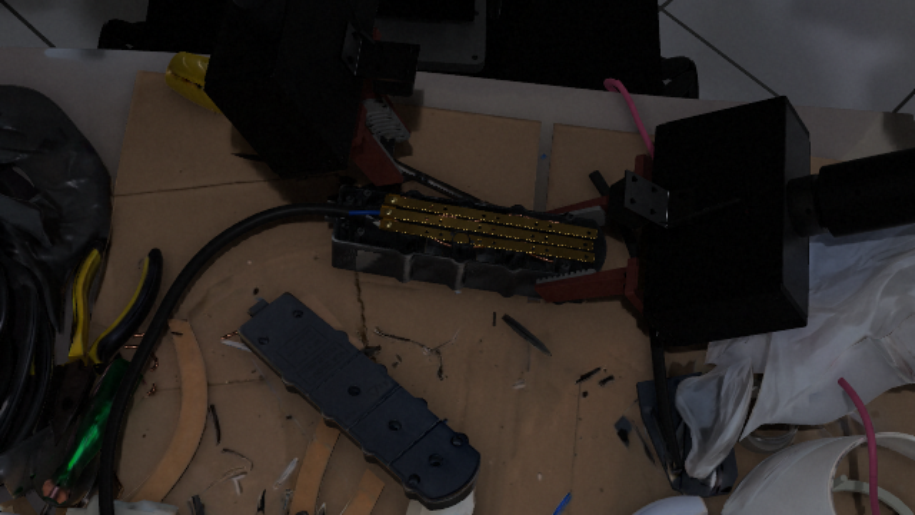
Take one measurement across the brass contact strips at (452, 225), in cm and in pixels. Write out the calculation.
Real size ≈ 14.9 cm
Endpoints: (361, 210), (593, 249)
Apparent size = √((593 - 361)² + (249 - 210)²) = 235 px
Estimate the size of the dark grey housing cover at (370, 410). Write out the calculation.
Real size ≈ 18.3 cm
Endpoints: (250, 308), (470, 494)
Apparent size = √((470 - 250)² + (494 - 308)²) = 288 px
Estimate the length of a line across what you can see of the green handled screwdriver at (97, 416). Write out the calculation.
Real size ≈ 9.6 cm
Endpoints: (54, 501), (126, 360)
Apparent size = √((126 - 54)² + (501 - 360)²) = 158 px
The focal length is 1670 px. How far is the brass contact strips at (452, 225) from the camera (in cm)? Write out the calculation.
Distance from the camera = focal length · real size / apparent size = 1670 · 14.9 / 235 = 105.9 cm
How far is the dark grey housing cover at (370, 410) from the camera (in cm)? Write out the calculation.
Distance from the camera = focal length · real size / apparent size = 1670 · 18.3 / 288 = 106.1 cm
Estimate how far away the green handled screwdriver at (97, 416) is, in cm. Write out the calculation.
Distance from the camera = focal length · real size / apparent size = 1670 · 9.6 / 158 = 101.5 cm
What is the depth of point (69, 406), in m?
1.008
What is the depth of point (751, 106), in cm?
102.9
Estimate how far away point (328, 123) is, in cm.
92.3
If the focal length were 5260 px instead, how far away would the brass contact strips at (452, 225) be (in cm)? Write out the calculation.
Distance from the camera = focal length · real size / apparent size = 5260 · 14.9 / 235 = 333.5 cm
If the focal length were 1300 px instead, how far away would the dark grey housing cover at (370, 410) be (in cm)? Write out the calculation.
Distance from the camera = focal length · real size / apparent size = 1300 · 18.3 / 288 = 82.6 cm
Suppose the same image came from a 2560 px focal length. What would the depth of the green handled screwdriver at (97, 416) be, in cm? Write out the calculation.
Distance from the camera = focal length · real size / apparent size = 2560 · 9.6 / 158 = 155.5 cm
